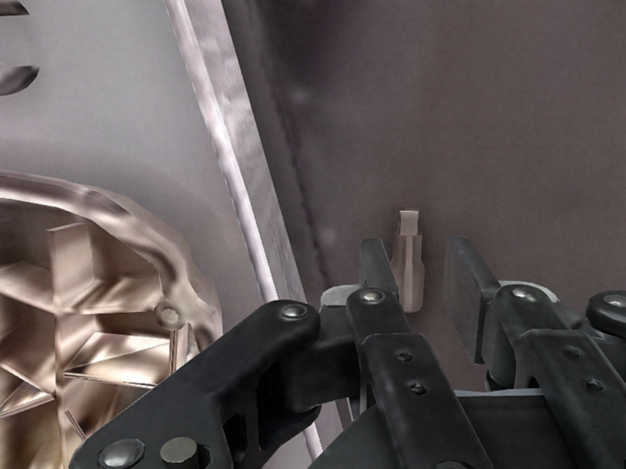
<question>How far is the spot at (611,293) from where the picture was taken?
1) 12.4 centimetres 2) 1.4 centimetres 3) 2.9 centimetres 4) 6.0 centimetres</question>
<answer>1)</answer>
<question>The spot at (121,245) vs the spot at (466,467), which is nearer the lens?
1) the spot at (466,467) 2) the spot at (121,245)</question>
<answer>1)</answer>
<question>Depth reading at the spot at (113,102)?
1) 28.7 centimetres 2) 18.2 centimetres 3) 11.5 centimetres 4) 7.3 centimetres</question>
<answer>2)</answer>
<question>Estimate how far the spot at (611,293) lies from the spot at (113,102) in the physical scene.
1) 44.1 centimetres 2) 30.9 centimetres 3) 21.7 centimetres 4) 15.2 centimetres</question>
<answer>4)</answer>
